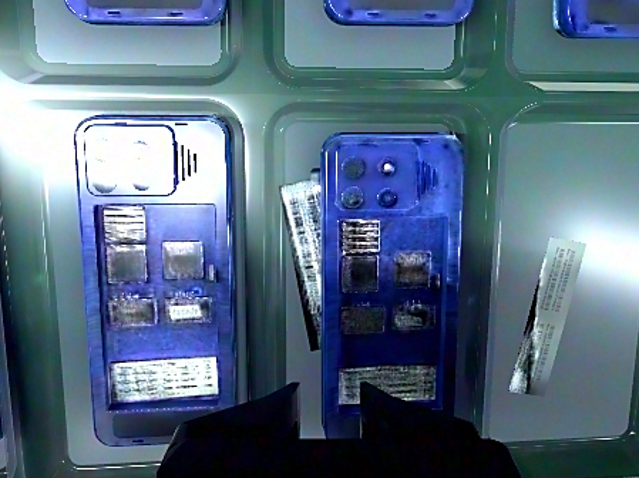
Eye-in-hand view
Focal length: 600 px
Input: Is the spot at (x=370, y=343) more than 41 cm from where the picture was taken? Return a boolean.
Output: false
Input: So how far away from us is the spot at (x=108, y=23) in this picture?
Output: The depth of the spot at (x=108, y=23) is 21.4 cm.
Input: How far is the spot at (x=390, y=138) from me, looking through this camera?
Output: The camera is separated from the spot at (x=390, y=138) by 22.3 cm.
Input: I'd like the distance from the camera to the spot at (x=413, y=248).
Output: Measured from the camera, the spot at (x=413, y=248) is 24.0 cm away.
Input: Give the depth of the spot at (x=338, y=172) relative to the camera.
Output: In this image, the depth of the spot at (x=338, y=172) is roughly 22.2 cm.
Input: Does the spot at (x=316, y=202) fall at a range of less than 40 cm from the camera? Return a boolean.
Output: true
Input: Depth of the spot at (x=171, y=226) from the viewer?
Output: The spot at (x=171, y=226) appears at a camera distance of 23.0 cm.
